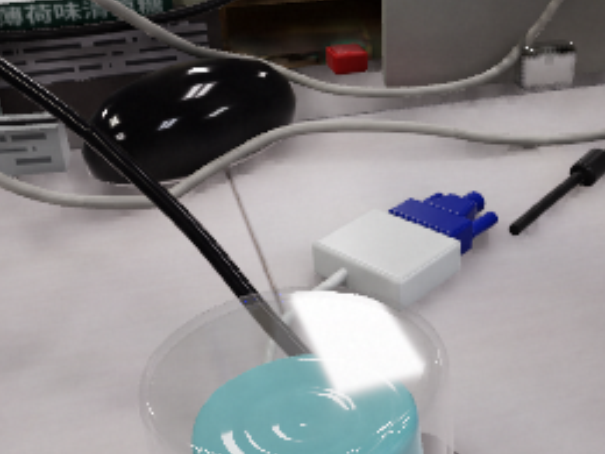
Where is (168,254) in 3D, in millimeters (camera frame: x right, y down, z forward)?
(-53, 13, 379)

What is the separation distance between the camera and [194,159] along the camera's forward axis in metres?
0.431

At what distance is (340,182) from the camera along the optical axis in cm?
42.9

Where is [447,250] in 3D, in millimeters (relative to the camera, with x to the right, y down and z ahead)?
(57, 9, 340)

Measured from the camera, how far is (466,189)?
416mm

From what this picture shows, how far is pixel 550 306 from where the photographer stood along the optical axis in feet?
1.075

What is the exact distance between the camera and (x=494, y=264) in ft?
1.170

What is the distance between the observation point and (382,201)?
41.0 centimetres

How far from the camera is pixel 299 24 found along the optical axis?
618mm

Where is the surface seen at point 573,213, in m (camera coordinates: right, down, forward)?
(0.124, -0.006, 0.390)

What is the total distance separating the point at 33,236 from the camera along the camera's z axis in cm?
40.0

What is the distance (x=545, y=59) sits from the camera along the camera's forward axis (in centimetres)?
51.3
